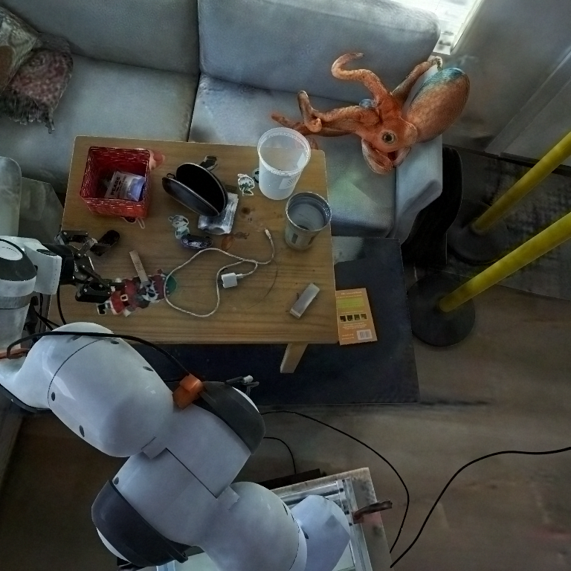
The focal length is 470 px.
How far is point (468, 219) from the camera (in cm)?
226.1
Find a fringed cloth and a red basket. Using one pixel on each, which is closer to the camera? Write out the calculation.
Fringed cloth: pixel (19, 103), depth ≈ 170.4 cm
Red basket: pixel (122, 156), depth ≈ 103.7 cm
Comparison: 103.7 < 170.4
Closer to the camera: red basket
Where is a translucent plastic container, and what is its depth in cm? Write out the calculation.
Location: (283, 161)
Edges: (283, 127), (286, 198)
Size in pixels = √((286 − 283)² + (198 − 127)²) = 71 px
True size ≈ 16.2 cm
Depth = focal length × true size ÷ size in pixels = 470 × 16.2 ÷ 71 = 107.2 cm
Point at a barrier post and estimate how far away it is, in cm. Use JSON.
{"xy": [428, 299], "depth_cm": 208.3}
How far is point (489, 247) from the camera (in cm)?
223.7
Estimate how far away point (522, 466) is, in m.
1.930
